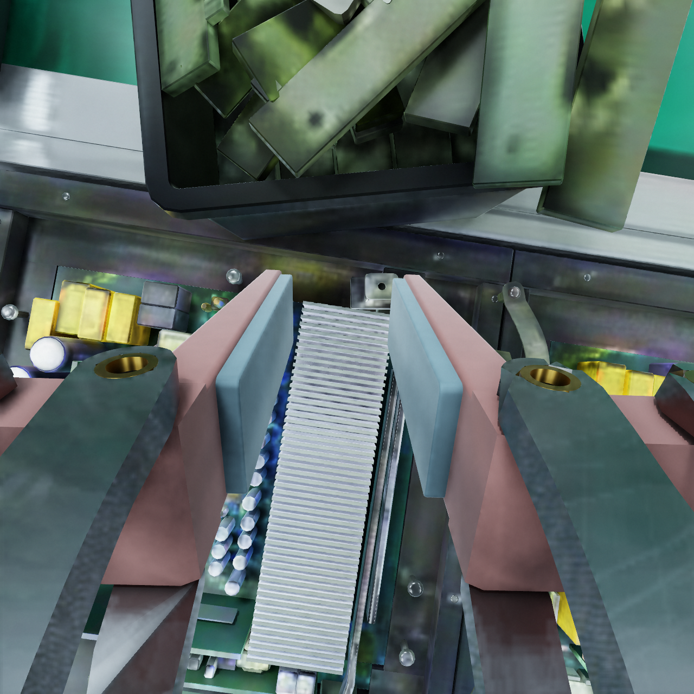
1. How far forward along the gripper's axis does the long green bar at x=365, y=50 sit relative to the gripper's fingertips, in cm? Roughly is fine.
About 5 centimetres along the axis.
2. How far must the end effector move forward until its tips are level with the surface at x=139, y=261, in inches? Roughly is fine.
5 inches from the fingertips.
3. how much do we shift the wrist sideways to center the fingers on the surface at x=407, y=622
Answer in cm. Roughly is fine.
Close to 4 centimetres to the right.
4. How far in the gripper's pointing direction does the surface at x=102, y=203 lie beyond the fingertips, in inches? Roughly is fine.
5 inches from the fingertips.
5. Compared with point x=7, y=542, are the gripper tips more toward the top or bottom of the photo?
The gripper tips are nearer the top of the photo than point x=7, y=542.
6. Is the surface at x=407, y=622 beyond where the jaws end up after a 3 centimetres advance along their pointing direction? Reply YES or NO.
YES
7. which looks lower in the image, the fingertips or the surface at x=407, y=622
The surface at x=407, y=622 is lower in the image.
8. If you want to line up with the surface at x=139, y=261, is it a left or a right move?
I'd say left.
